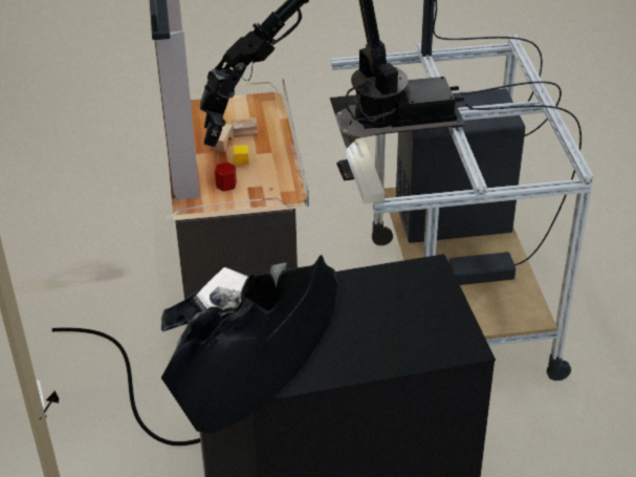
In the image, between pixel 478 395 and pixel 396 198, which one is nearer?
pixel 478 395

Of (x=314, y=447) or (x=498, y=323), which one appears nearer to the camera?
(x=314, y=447)

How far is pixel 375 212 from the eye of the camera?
2.20m

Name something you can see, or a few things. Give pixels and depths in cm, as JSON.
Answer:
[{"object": "plain wooden block", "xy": [246, 129], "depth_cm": 238.3}, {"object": "red hexagonal block", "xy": [225, 177], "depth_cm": 222.7}, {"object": "black jacket", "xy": [209, 390], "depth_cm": 185.3}]

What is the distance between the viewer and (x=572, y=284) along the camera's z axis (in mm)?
2396

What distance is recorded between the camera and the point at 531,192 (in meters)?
2.22

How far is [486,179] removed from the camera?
2.60 metres

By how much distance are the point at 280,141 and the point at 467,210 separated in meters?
0.52

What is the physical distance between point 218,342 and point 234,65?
0.53 meters

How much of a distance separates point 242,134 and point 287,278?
45.5cm

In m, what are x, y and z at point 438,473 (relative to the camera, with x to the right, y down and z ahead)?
(0.217, 0.423, 2.091)

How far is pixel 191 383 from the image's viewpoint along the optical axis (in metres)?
1.87

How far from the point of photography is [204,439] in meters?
2.08

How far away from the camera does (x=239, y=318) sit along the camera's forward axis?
6.455 feet

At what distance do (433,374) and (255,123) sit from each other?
0.72 m

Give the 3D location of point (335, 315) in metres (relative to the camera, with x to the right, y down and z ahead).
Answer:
(0.031, 0.132, 2.012)

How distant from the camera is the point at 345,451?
1.99m

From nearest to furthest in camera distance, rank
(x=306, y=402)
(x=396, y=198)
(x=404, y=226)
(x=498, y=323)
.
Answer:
(x=306, y=402), (x=396, y=198), (x=498, y=323), (x=404, y=226)
